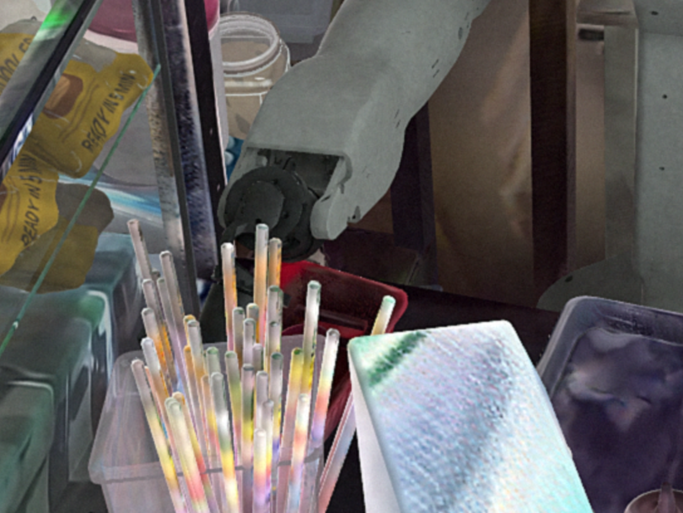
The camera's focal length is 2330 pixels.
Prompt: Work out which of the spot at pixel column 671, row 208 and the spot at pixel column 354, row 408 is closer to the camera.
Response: Checking the spot at pixel column 671, row 208 against the spot at pixel column 354, row 408, the one with less depth is the spot at pixel column 354, row 408.

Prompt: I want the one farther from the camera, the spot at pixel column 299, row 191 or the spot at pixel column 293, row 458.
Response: Looking at the spot at pixel column 299, row 191 and the spot at pixel column 293, row 458, the one further back is the spot at pixel column 299, row 191.

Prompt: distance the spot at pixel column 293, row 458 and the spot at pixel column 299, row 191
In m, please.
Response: The estimated distance from the spot at pixel column 299, row 191 to the spot at pixel column 293, row 458 is 0.51 metres.

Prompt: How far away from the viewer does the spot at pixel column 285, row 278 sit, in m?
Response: The distance from the camera to the spot at pixel column 285, row 278 comes out to 1.97 metres.

